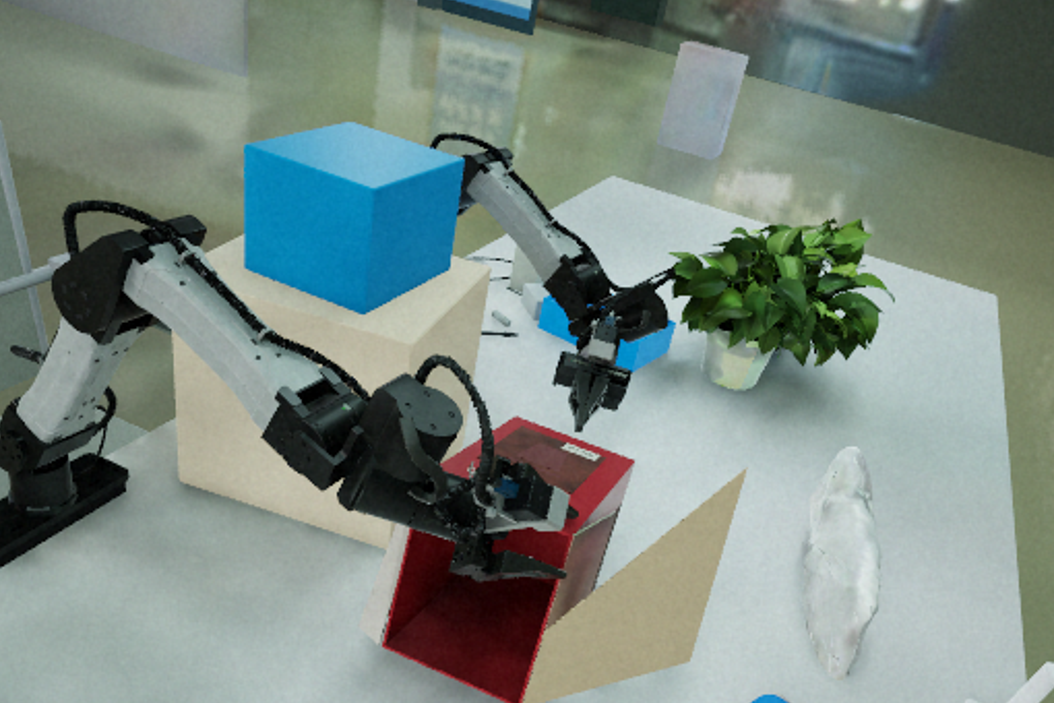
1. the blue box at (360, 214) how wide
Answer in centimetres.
25
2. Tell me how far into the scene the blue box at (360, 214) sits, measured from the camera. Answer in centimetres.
95
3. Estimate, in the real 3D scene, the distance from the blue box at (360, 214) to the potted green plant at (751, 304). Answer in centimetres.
82
